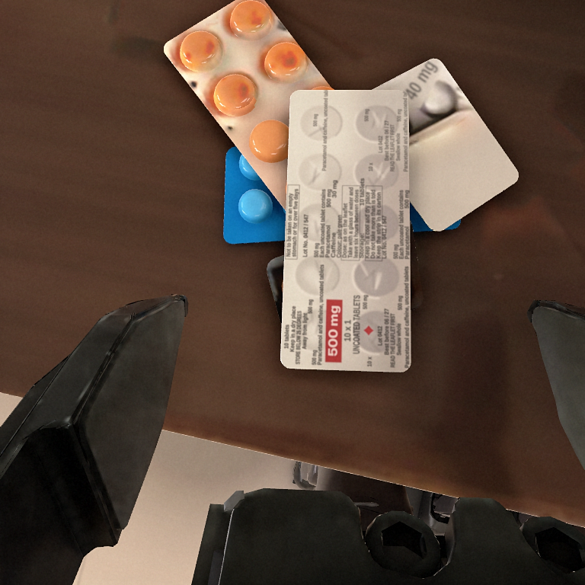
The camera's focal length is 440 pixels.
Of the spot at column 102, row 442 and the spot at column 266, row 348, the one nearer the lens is the spot at column 102, row 442.
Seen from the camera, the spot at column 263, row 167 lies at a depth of 17.1 centimeters.
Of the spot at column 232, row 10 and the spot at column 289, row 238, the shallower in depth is the spot at column 289, row 238.
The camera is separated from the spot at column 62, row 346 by 17.2 centimeters.
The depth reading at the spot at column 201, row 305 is 17.3 centimeters.
